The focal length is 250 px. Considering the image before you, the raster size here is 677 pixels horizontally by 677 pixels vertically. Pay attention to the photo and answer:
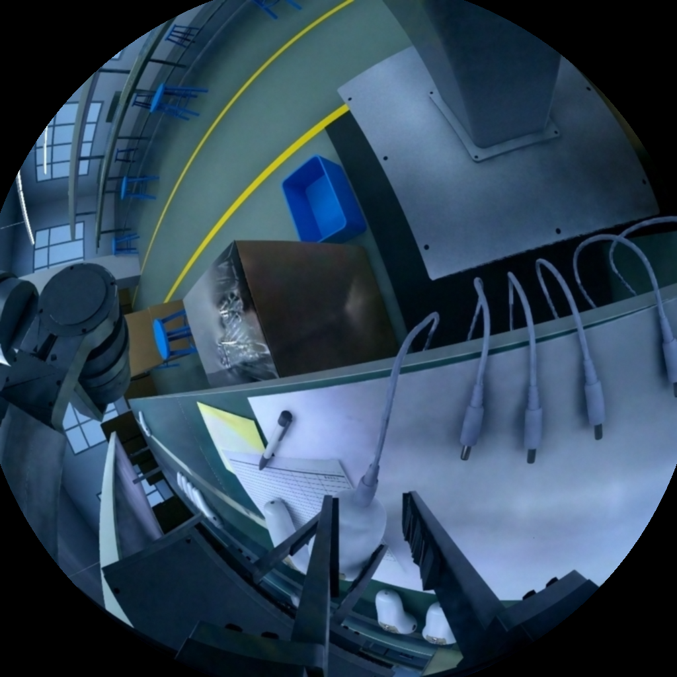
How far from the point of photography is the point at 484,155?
0.935 ft

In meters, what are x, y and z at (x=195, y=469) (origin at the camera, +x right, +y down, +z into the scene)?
(-0.492, 0.449, 0.675)

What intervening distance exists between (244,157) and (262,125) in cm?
22.4

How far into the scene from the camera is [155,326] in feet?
4.791

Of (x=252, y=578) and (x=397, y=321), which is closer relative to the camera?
(x=252, y=578)

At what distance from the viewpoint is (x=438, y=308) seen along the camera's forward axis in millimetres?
827

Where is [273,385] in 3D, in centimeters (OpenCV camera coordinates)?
(-6.5, 4.7, 23.9)

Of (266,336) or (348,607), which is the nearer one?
(348,607)

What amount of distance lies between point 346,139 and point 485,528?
1.206 metres

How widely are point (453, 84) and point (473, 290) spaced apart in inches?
26.56

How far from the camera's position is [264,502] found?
36.1 centimetres

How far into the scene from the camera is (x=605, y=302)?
461 millimetres

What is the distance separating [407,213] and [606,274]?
0.728m

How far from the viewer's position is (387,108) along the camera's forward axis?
34.9 centimetres

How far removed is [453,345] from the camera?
154 millimetres

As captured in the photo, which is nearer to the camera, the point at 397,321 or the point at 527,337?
the point at 527,337

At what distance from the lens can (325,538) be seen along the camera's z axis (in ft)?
0.224
